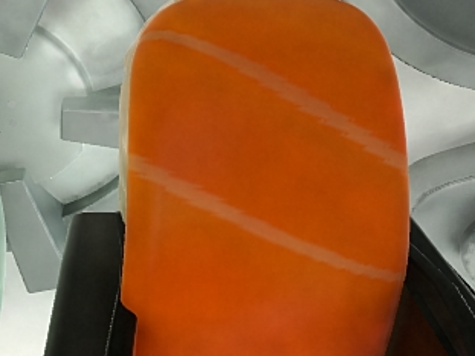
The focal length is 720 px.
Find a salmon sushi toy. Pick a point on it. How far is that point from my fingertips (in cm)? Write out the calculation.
Where the fingertips would meet: at (235, 275), depth ≈ 8.7 cm
Salmon sushi toy: at (210, 185), depth ≈ 6.1 cm
Forward = object depth − fingertip depth = 6.1 − 8.7 = -2.6 cm
Right of the fingertips ≈ -0.6 cm
Down from the fingertips ≈ -1.2 cm
Distance = √(forward² + right² + down²) = √((-2.6)² + (-0.6)² + (-1.2)²) = 2.9 cm
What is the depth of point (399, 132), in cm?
6.5
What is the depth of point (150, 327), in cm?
6.3
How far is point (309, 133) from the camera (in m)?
0.062
